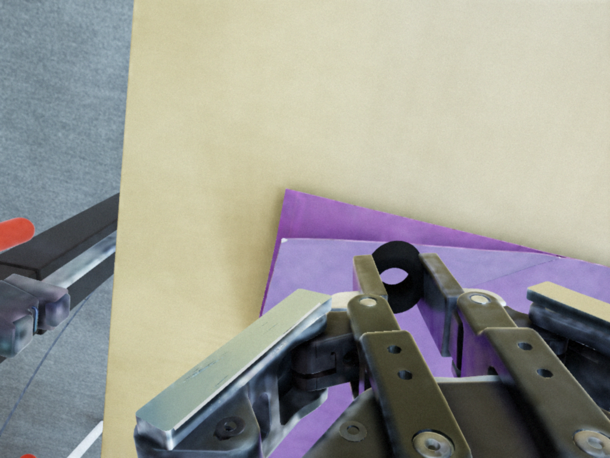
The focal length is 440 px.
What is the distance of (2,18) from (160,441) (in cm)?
119.5

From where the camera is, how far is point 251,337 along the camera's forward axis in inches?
4.03

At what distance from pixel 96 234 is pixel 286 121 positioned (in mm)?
415

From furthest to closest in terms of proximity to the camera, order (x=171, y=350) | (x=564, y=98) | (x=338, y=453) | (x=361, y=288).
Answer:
(x=171, y=350) > (x=564, y=98) > (x=361, y=288) > (x=338, y=453)

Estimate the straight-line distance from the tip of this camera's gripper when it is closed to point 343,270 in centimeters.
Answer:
7.9

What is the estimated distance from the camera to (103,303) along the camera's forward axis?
118.8 centimetres

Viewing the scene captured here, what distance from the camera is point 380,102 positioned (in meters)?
0.25

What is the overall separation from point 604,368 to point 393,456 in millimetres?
74

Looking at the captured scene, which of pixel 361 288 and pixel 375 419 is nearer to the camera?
pixel 375 419

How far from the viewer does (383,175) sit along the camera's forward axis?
266 mm

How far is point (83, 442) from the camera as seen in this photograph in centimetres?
126.0

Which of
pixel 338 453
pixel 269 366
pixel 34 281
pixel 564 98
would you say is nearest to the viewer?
pixel 338 453

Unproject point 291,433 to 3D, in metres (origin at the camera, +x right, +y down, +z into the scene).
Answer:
(-0.010, 0.153, 0.328)

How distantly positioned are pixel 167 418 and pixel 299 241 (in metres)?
0.15

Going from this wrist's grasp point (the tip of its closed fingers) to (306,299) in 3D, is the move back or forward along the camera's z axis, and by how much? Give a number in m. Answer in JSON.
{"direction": "back", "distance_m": 0.051}

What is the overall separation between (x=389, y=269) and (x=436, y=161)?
0.07 m

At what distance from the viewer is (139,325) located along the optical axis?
0.32m

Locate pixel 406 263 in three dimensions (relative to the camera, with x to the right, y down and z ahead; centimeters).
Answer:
(3.7, 1.2, 16.0)

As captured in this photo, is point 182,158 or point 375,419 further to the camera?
point 182,158

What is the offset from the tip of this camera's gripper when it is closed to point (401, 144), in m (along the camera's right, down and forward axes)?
(0.023, -0.069, 0.087)

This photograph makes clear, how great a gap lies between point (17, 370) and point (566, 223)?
149.3 cm

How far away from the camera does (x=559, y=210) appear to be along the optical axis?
0.866ft

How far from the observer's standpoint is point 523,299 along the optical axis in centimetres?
27.2

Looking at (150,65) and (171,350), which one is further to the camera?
(171,350)

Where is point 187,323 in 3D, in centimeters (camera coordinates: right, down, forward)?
(-8.4, 6.7, 31.4)

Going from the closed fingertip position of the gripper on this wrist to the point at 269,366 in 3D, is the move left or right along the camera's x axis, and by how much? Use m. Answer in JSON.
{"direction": "left", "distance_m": 0.043}

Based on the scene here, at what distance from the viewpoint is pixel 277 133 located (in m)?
0.26
